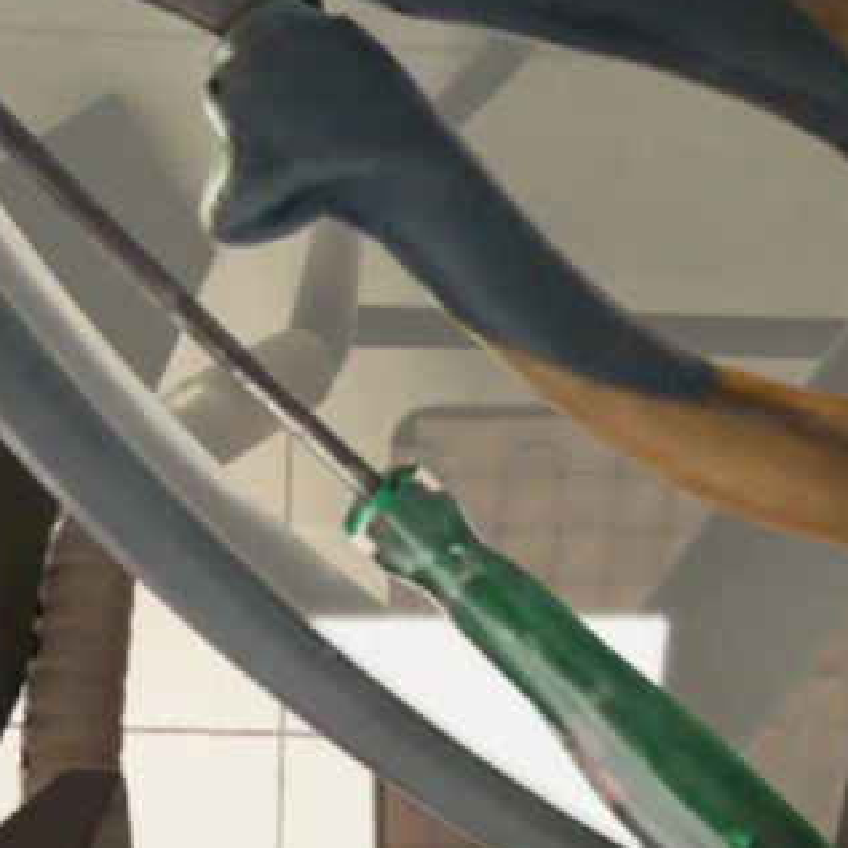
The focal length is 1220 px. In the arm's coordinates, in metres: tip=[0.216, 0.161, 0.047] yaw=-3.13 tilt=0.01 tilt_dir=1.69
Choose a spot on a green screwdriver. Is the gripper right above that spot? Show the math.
Green screwdriver: pixel (426, 547)
Going straight down, the gripper lands at: (421, 395)
Gap right in the picture: about 0.001 m
Gap up in the picture: about -0.016 m
Picture right, in the arm's axes = (cos(yaw), sin(yaw)) = (cos(-3.13), sin(-3.13)) = (-1.000, -0.012)
Picture up, in the arm's axes = (-sin(yaw), cos(yaw)) = (0.012, -1.000)
Move = gap right * picture right + gap up * picture up = 0.001 * (-1.000, -0.012) + (-0.016) * (0.012, -1.000) = (-0.001, 0.016) m
Target = tip + move = (0.216, 0.161) + (-0.001, 0.016) = (0.215, 0.177) m
Distance to move = sqrt((-0.001)^2 + 0.016^2) = 0.016 m
Lined up (within 0.02 m)? 0.016 < 0.02, so yes
